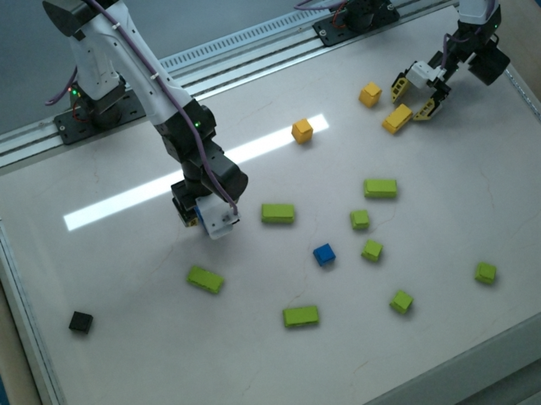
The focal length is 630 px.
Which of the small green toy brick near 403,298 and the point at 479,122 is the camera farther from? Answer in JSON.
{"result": "point at 479,122"}

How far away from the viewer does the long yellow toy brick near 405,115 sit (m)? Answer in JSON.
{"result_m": 1.34}

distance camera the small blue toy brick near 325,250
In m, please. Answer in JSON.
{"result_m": 1.21}

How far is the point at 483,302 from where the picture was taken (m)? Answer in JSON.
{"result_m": 1.21}

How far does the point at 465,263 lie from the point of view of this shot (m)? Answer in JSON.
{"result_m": 1.24}

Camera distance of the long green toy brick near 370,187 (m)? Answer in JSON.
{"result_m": 1.27}

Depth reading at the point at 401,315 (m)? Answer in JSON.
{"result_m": 1.19}

